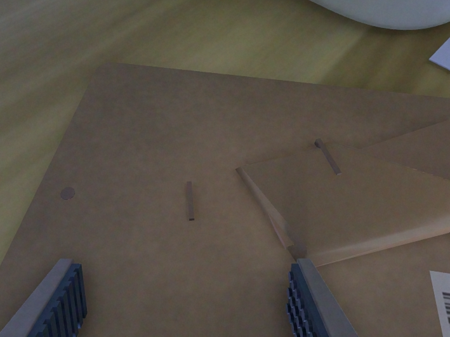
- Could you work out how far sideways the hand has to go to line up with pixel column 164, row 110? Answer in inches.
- 0.5 inches left
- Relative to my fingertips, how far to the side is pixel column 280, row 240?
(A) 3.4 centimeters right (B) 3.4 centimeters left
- (A) 3.4 centimeters right
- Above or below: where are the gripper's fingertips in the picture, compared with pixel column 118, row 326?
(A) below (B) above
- (B) above
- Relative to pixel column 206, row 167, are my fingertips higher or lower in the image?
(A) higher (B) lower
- (B) lower
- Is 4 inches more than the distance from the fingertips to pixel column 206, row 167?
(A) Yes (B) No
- (A) Yes
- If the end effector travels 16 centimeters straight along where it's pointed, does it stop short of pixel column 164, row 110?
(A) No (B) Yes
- (A) No
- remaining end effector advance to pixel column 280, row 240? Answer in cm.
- 1.3 centimeters
